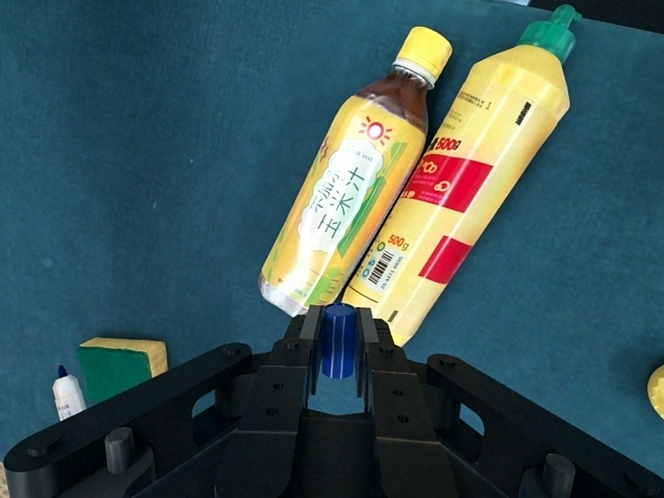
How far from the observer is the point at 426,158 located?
8.46 inches

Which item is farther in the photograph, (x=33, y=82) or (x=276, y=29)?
(x=33, y=82)

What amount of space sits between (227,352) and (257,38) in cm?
26.4

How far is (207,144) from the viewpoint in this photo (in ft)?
0.99

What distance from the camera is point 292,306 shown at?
0.796 ft

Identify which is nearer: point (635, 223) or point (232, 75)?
point (635, 223)

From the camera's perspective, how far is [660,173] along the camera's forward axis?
0.707 ft

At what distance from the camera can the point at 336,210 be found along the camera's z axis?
0.22 meters

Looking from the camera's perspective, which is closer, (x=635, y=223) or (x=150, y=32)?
(x=635, y=223)

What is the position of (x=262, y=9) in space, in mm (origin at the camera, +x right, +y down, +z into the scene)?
(-55, -189, 267)

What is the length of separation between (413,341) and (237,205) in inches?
7.65

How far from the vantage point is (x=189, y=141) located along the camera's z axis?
0.31m

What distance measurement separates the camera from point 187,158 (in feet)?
1.02

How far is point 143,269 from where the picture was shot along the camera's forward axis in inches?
13.74

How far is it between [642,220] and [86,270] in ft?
1.64

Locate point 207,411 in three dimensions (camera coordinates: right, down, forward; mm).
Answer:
(-40, 52, 108)

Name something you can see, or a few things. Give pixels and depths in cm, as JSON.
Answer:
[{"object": "yellow bottle", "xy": [483, 153], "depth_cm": 19.1}, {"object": "corn tea bottle", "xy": [392, 124], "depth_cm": 20.3}]

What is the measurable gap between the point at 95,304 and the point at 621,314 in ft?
1.60
